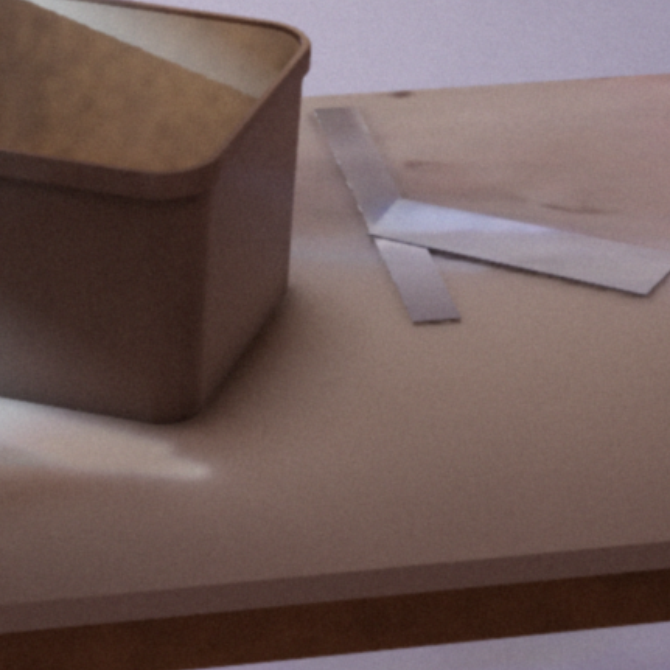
Between the tub @ (x=159, y=196) and the long thin grey strip @ (x=342, y=122), the one that lies farther from the camera is the long thin grey strip.
In camera coordinates, the spot at pixel (x=167, y=179) has a depth of 1.66 m.
Between the flat rectangular sheet @ (x=597, y=266) and the spot at pixel (x=240, y=633), the object deeper in the scene is the flat rectangular sheet @ (x=597, y=266).
Relative to the camera, the spot at pixel (x=78, y=39) sits at a depth of 1.89 m.
From the flat rectangular sheet @ (x=597, y=266) to the tub @ (x=159, y=196) it is 0.37 m.
The camera is separated from the spot at pixel (x=246, y=52) by 1.86 m.
The scene depth at the spot at pixel (x=195, y=154) is 1.90 m.
distance from the spot at pixel (x=198, y=373) to the long thin grey strip @ (x=342, y=122) is roughly 0.41 m
